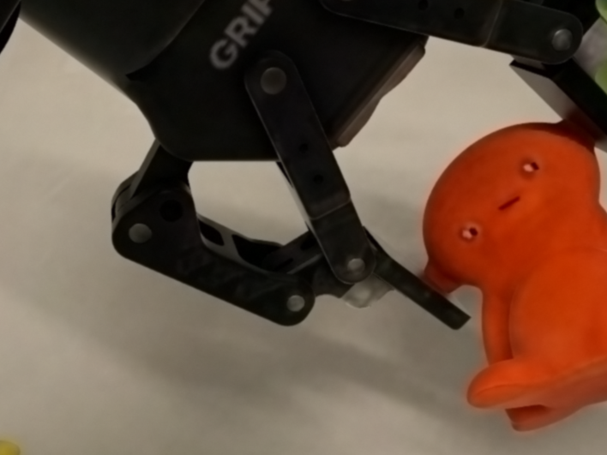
Between point [396, 241] and point [3, 32], the one that lies farther from the camera is point [396, 241].
From the viewpoint of this photo, point [100, 252] is 440 mm away.
Point [357, 231] appears at a camera distance of 188 mm.
Point [83, 185] appears at a camera distance of 491 mm.
Measured from the camera, the closer of point [93, 426] and point [328, 56] is point [328, 56].
